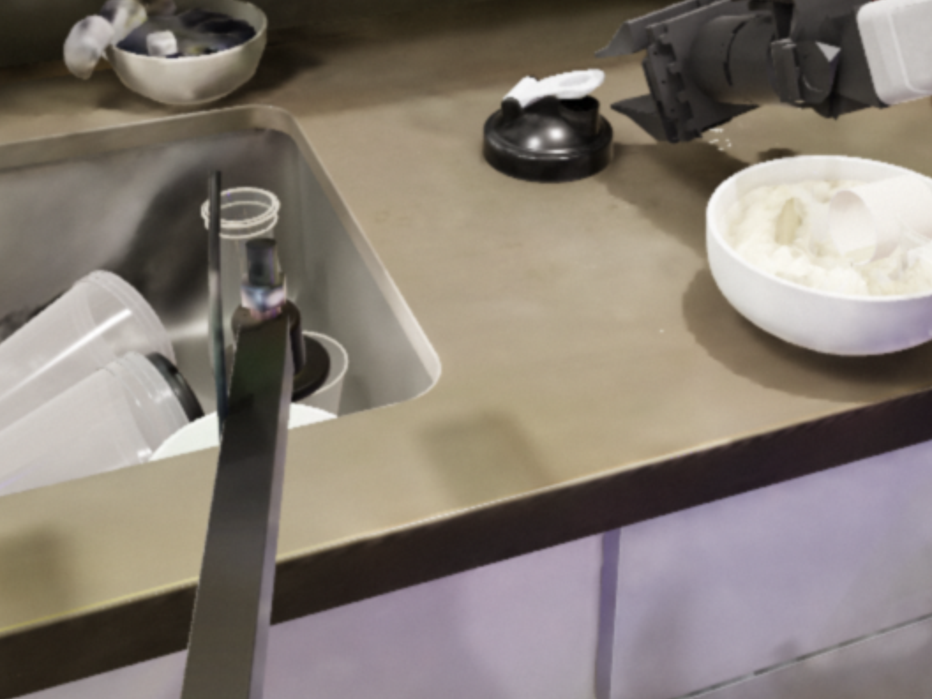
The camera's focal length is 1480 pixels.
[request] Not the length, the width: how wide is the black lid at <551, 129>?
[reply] 94 millimetres.
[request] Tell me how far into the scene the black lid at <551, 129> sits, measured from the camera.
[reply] 1048 millimetres.
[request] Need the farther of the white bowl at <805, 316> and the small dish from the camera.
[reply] The small dish.
